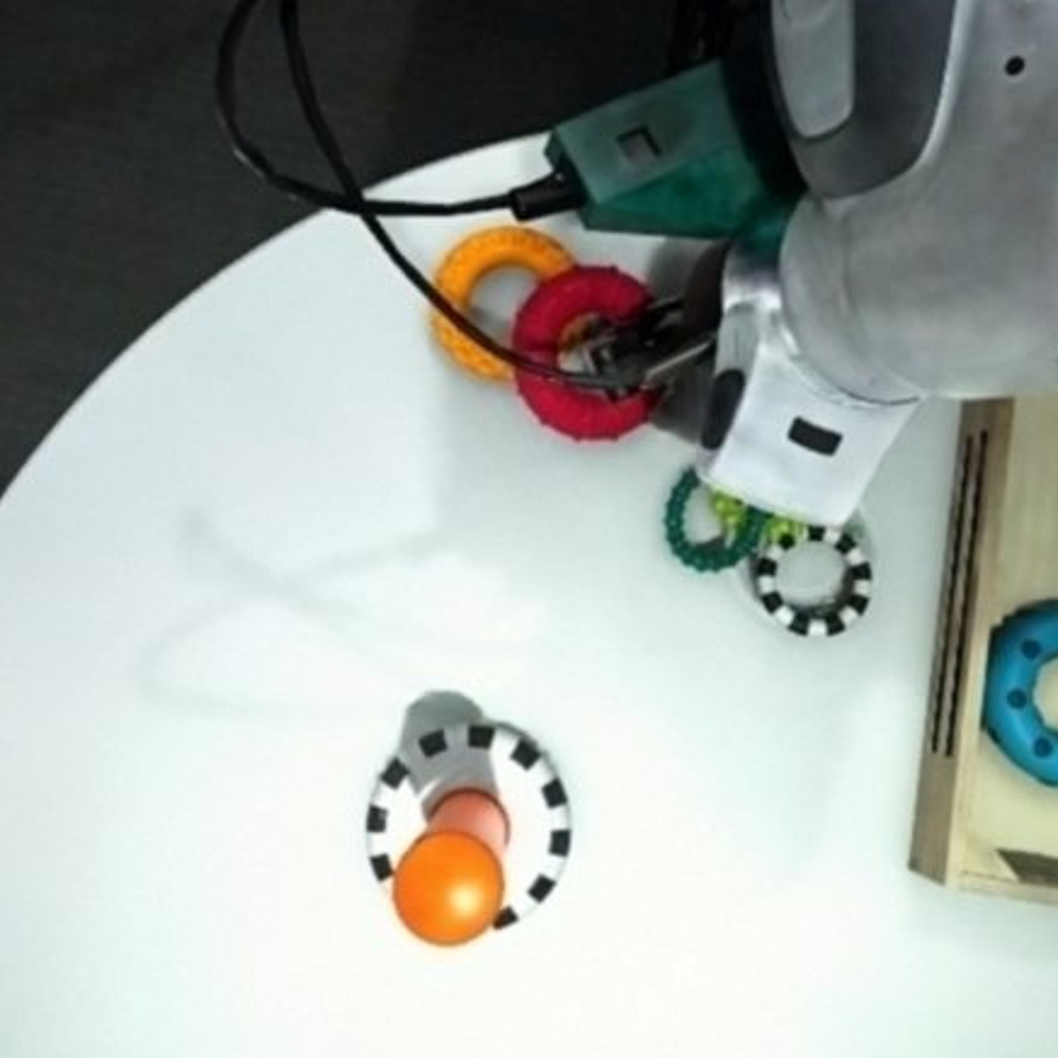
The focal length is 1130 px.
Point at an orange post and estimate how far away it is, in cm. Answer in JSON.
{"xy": [452, 787], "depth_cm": 57.6}
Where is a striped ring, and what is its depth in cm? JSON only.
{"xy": [772, 607], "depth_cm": 58.6}
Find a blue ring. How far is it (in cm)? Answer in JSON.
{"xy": [1008, 687], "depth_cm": 58.7}
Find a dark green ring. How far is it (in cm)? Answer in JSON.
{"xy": [675, 527], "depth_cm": 61.1}
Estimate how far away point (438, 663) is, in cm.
60.9
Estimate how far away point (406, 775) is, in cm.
57.4
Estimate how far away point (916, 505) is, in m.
0.63
